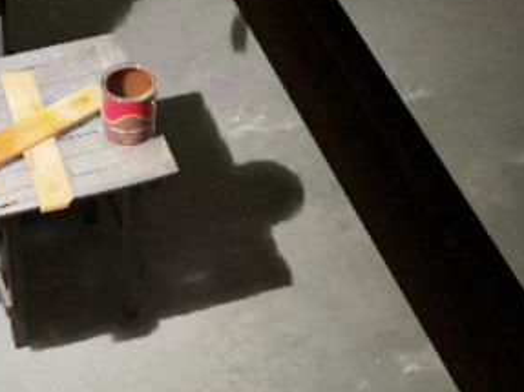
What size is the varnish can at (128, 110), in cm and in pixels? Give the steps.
True size ≈ 25.4 cm
Edge pixels: (128, 62), (128, 147)
Size in pixels = 147 - 62 = 85 px
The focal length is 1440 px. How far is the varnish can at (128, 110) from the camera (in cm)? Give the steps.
Distance from the camera = focal length · true size / size in pixels = 1440 · 25.4 / 85 = 430.3 cm
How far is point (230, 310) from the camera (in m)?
5.003
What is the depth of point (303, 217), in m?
5.259
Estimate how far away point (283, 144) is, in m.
5.482
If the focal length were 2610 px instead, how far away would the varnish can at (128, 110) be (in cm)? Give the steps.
Distance from the camera = focal length · true size / size in pixels = 2610 · 25.4 / 85 = 779.9 cm
